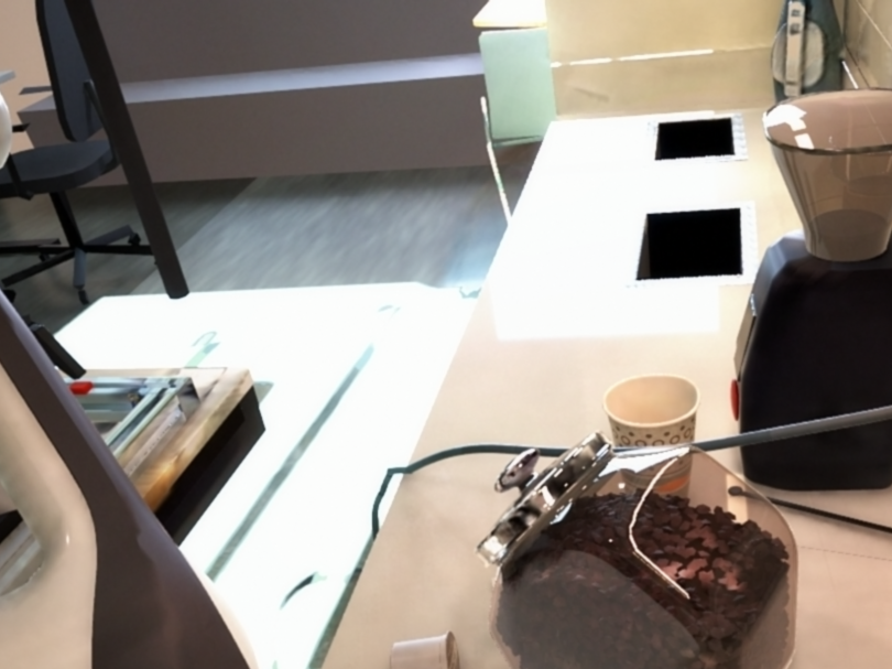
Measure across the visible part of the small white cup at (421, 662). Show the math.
True size ≈ 5.6 cm
Edge pixels: (389, 665), (459, 660)
Size in the image = √((459 - 389)² + (665 - 660)²) = 70 px
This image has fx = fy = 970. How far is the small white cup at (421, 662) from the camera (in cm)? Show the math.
Distance = focal length × true size / size in the image = 970 × 5.6 / 70 = 77.6 cm
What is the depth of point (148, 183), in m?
1.387
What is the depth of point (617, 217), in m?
1.568
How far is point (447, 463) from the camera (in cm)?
103.0
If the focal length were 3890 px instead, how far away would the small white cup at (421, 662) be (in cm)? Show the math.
Distance = focal length × true size / size in the image = 3890 × 5.6 / 70 = 311.2 cm
